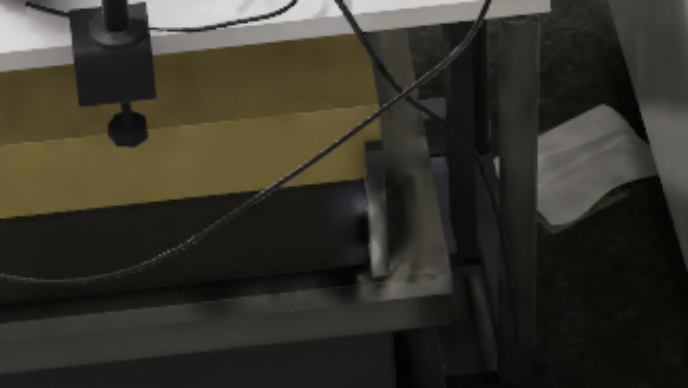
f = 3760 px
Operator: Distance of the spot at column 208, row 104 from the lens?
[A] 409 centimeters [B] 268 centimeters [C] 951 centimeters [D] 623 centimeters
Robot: [A] 409 centimeters
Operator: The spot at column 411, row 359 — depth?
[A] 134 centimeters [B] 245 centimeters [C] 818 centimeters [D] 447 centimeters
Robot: [D] 447 centimeters
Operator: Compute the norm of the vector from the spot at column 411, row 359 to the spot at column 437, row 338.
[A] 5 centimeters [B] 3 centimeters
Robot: [A] 5 centimeters
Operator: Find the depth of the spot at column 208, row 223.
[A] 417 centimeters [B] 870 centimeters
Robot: [A] 417 centimeters
